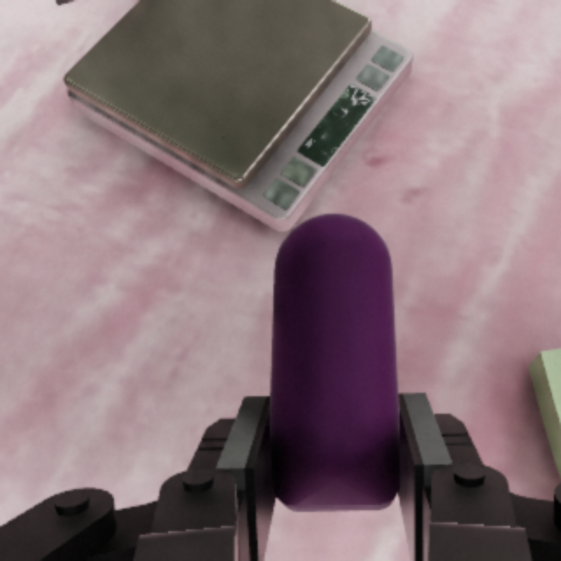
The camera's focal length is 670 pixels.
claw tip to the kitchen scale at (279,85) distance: 7.0 inches
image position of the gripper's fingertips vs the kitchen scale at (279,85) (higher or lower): lower
